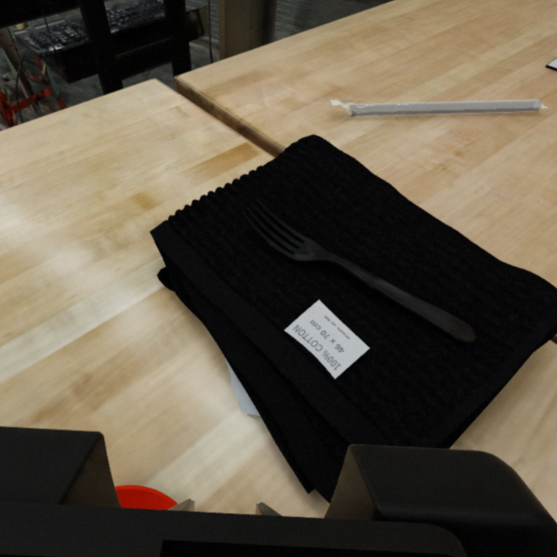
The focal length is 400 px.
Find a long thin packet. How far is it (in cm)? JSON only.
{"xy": [433, 109], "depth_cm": 43.9}
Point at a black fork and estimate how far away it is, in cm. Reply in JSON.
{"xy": [316, 254], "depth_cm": 26.6}
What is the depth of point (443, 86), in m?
0.491
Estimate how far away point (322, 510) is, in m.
0.208
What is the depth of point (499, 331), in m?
0.230
